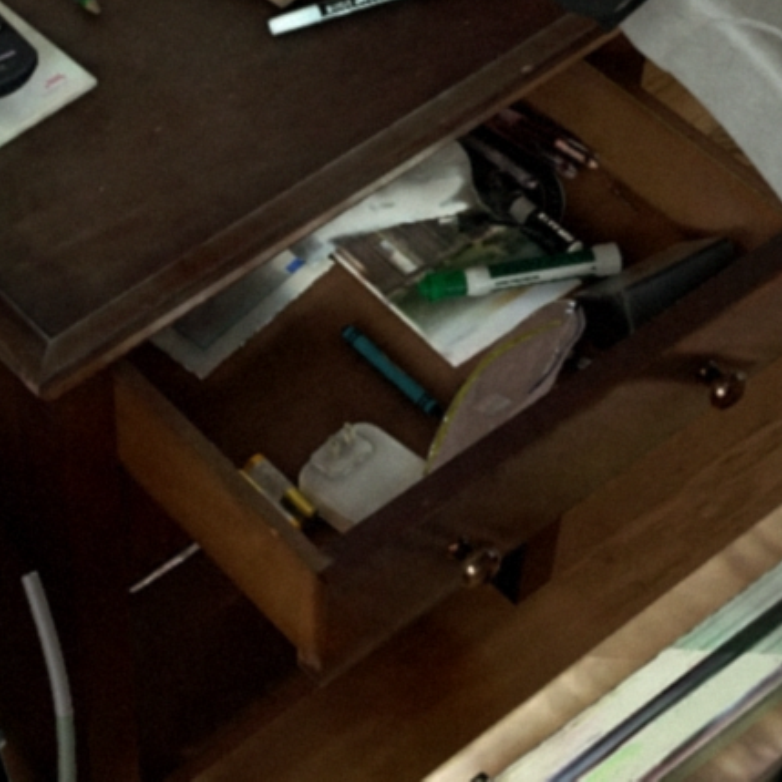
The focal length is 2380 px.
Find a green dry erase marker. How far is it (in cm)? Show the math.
Pixel: (555, 263)
Edge pixels: (467, 282), (621, 257)
Size in the image = sqrt((621 - 467)^2 + (282 - 257)^2) = 156 px
Physical size ≈ 9.3 cm
Distance = focal length * physical size / size in the image = 2380 * 9.3 / 156 = 141.9 cm
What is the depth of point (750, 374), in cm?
138.3
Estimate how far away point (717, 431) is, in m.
2.007
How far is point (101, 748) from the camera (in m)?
1.560
